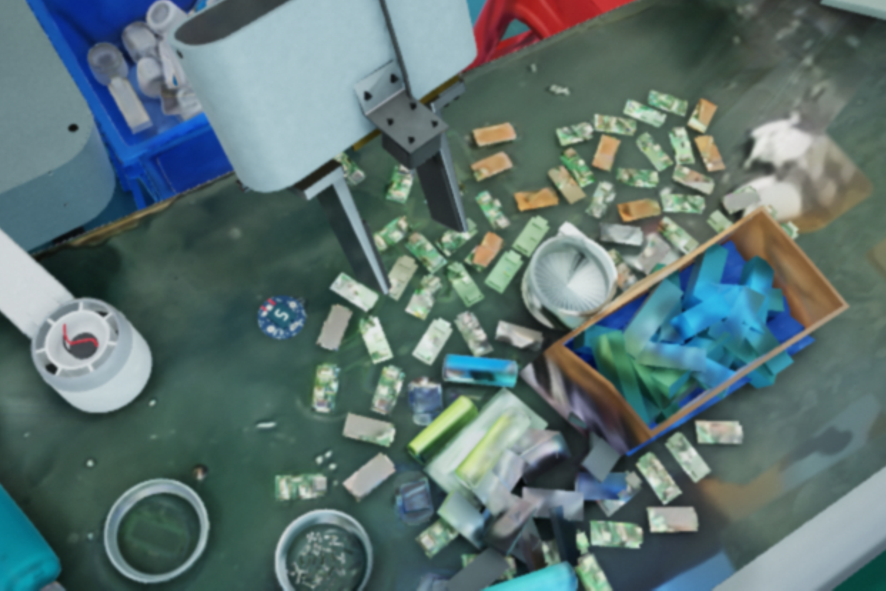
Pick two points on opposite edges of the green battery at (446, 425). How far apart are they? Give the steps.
True size ≈ 5.2 cm
Opposite edges: (413, 457), (472, 402)
Apparent size = √((472 - 413)² + (457 - 402)²) = 81 px
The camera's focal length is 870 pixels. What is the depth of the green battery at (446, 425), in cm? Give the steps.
Depth = focal length × true size / apparent size = 870 × 5.2 / 81 = 55.9 cm
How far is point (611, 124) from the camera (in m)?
0.694
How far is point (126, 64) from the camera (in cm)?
151.9
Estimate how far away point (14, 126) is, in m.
1.094
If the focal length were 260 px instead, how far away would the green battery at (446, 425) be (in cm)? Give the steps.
Depth = focal length × true size / apparent size = 260 × 5.2 / 81 = 16.7 cm
